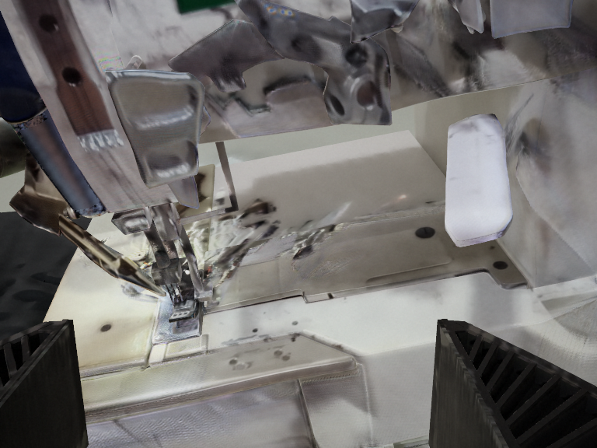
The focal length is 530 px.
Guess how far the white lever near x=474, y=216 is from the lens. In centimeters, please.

17.2 centimeters from the camera.

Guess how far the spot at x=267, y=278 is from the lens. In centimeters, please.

33.5 centimeters from the camera.

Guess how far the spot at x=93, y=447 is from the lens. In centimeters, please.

29.8 centimeters from the camera.

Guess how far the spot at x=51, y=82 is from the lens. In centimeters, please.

21.2 centimeters from the camera.

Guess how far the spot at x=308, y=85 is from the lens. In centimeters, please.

22.2 centimeters from the camera.

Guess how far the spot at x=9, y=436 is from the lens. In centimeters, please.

7.2 centimeters from the camera.

